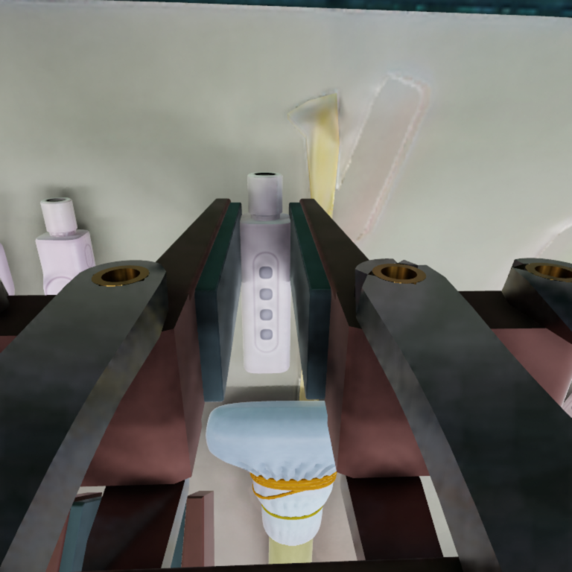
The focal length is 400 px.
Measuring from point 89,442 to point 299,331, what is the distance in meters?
0.05

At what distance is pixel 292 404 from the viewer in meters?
0.16

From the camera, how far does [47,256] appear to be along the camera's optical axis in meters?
0.13

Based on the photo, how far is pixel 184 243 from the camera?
0.07 meters

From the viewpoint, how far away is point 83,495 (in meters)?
0.11

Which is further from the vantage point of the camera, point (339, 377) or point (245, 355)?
point (245, 355)

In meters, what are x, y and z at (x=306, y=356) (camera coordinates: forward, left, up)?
(0.061, -0.003, -0.011)

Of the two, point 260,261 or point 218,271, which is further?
point 260,261

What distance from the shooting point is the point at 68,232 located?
0.420 ft

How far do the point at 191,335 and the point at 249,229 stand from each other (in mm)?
52

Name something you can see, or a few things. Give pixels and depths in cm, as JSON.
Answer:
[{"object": "yellow tape strip", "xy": [325, 154], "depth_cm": 12.9}]

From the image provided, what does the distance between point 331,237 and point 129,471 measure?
1.96 inches

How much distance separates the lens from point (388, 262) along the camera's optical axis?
0.05 metres

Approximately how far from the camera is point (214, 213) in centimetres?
9.2

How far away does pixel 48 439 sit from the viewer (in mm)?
22

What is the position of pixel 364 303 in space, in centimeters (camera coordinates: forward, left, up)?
(4.1, -0.8, -0.2)

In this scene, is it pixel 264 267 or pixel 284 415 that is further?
pixel 284 415

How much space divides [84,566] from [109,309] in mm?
29
